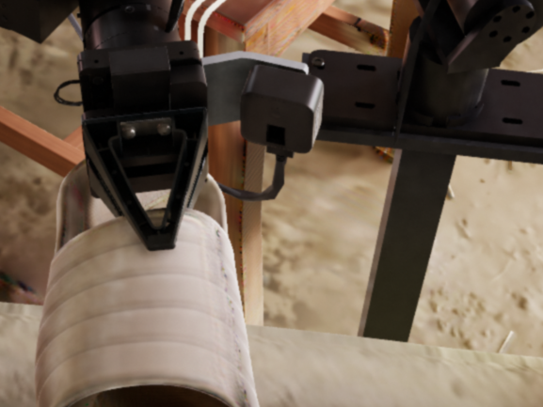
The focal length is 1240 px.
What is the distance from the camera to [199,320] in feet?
2.025

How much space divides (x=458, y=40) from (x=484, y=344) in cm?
60.1

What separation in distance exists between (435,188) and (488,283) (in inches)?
19.39

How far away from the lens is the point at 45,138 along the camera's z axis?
1.332 metres

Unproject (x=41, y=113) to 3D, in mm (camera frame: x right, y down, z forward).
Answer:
(-289, -114, 1558)

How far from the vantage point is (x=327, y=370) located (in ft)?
3.068

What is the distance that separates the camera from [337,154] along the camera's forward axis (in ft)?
5.085

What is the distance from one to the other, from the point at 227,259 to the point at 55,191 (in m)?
0.860

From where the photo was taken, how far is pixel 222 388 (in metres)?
0.599

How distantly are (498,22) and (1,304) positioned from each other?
1.422ft

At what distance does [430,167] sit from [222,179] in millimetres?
252

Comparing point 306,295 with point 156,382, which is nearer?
point 156,382

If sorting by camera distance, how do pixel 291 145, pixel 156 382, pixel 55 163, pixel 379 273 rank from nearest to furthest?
pixel 156 382 < pixel 291 145 < pixel 379 273 < pixel 55 163

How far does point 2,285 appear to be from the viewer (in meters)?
1.396

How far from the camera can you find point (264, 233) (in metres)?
1.463

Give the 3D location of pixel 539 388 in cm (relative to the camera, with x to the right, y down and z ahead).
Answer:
(20.3, 14.1, 93.8)

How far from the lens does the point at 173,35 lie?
0.711 metres

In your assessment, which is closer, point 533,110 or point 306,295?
point 533,110

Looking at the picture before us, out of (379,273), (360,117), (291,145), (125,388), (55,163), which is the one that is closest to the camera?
(125,388)

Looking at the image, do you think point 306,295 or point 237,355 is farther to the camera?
point 306,295

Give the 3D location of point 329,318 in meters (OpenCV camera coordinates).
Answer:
(0.066, 0.129, 1.392)

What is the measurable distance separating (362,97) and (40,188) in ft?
2.180

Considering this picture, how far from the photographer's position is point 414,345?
3.149ft
